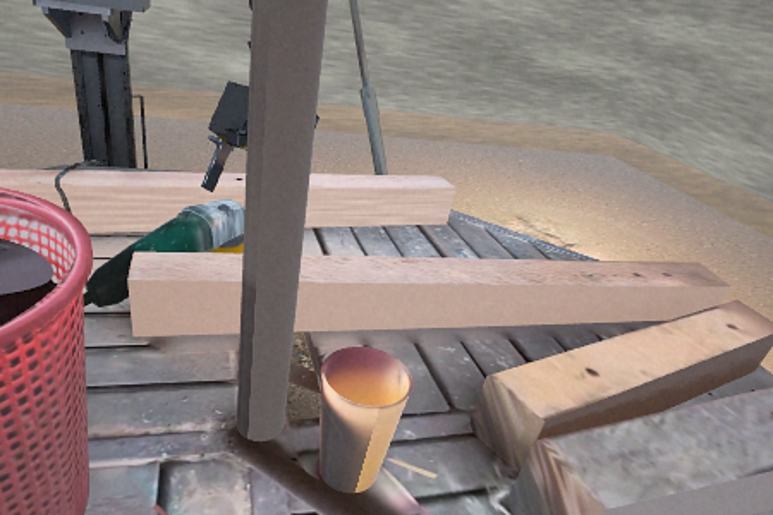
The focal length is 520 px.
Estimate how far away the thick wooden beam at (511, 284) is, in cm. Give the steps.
Actual size: about 10.3 cm
Opposite edges: (511, 259), (511, 325)
Size in pixels = 325 - 259 = 66 px
Distance = focal length * actual size / size in pixels = 520 * 10.3 / 66 = 81.2 cm
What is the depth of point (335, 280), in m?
0.659
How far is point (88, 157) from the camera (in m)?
1.493
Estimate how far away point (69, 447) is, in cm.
36.1
